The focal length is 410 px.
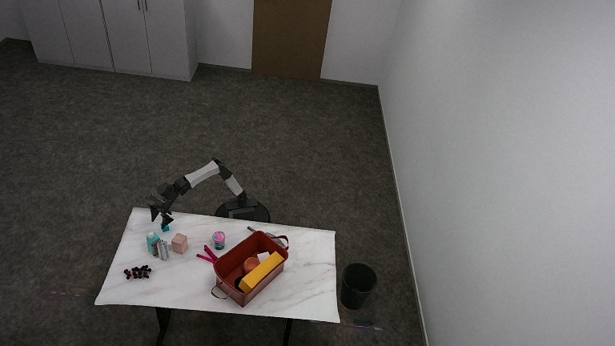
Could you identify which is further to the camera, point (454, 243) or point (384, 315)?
point (384, 315)

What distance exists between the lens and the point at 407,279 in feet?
10.742

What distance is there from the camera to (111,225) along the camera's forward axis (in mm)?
3312

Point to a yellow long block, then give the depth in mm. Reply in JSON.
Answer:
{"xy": [270, 264], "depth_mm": 2179}

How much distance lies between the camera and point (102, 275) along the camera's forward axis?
2970 millimetres

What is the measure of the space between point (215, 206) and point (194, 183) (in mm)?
1392

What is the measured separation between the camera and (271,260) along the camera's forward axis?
7.222ft

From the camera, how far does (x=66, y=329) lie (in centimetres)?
265.5

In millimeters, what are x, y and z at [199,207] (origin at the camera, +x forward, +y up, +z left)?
(3567, -301, 930)

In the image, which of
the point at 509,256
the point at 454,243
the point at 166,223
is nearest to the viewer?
the point at 509,256

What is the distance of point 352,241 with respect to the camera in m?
3.499

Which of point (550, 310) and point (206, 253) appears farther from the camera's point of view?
point (206, 253)

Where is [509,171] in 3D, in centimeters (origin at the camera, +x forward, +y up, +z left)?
(206.2, 0.6, -100.9)

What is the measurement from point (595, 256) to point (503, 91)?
41.66 inches

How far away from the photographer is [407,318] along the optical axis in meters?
3.020

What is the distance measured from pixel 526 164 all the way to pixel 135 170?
321.7cm

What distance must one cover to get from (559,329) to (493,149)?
3.233 feet

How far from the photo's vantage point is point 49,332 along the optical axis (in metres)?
2.627

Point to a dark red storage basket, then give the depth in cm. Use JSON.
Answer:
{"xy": [223, 265], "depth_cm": 219.1}
